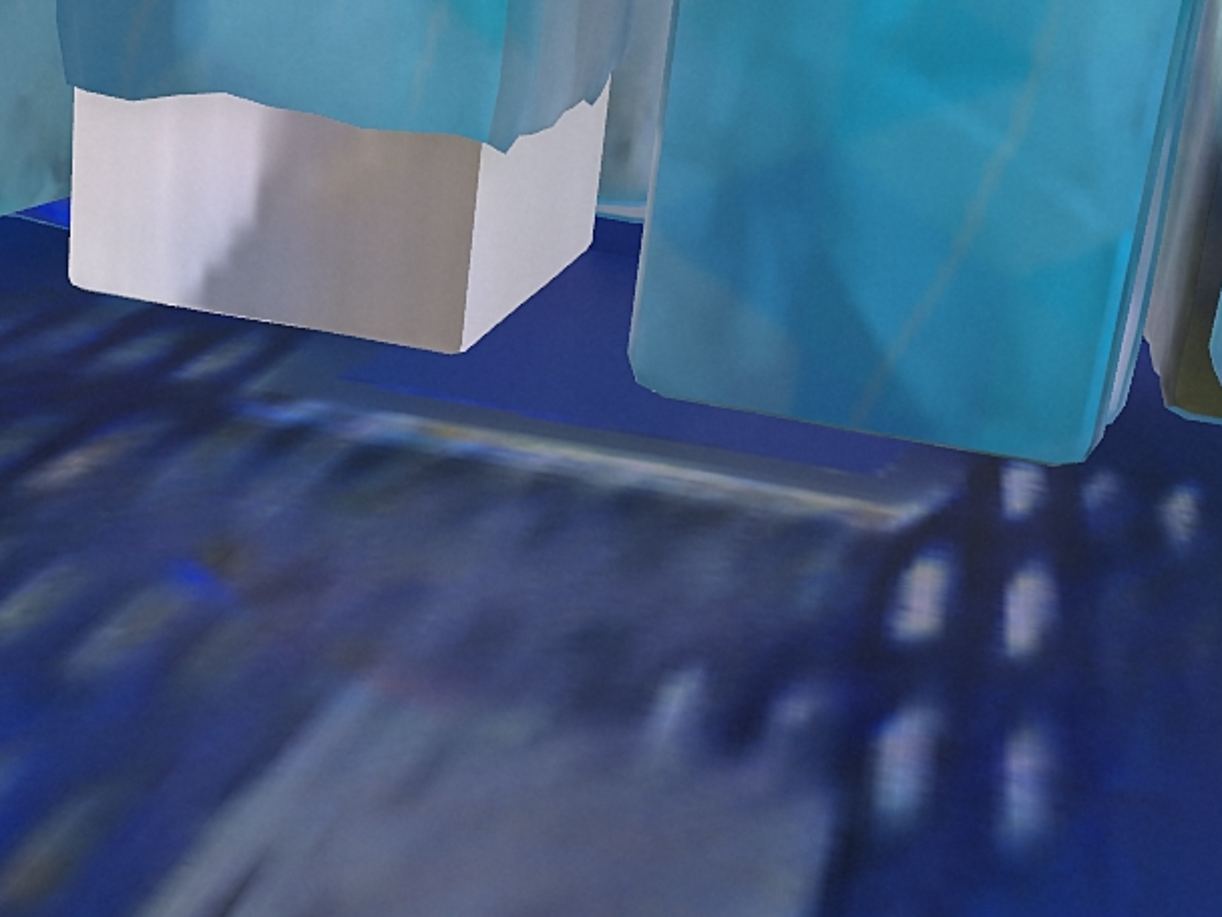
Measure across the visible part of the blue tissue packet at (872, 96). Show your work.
Physical span: about 6.7 cm
Edge pixels: (665, 60), (1161, 147)
Span in the image = sqrt((1161 - 665)^2 + (147 - 60)^2) = 504 px
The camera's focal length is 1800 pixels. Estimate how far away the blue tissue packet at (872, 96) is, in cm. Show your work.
Depth = focal length * physical span / span in the image = 1800 * 6.7 / 504 = 23.9 cm
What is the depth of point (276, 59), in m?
0.249
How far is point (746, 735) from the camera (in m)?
0.266
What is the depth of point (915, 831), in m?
0.248
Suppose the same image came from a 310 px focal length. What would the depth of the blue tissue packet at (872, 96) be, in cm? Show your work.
Depth = focal length * physical span / span in the image = 310 * 6.7 / 504 = 4.1 cm
